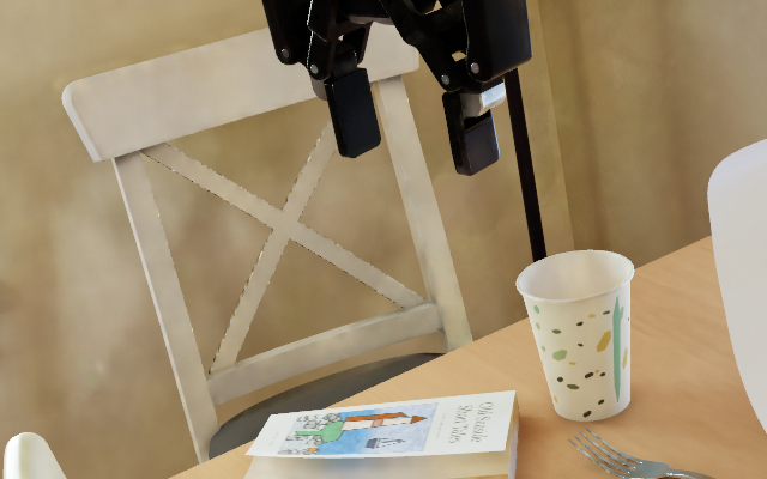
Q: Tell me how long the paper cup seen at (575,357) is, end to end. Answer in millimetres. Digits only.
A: 131
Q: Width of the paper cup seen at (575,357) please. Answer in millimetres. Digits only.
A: 72
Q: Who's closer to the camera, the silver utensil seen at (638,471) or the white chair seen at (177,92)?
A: silver utensil
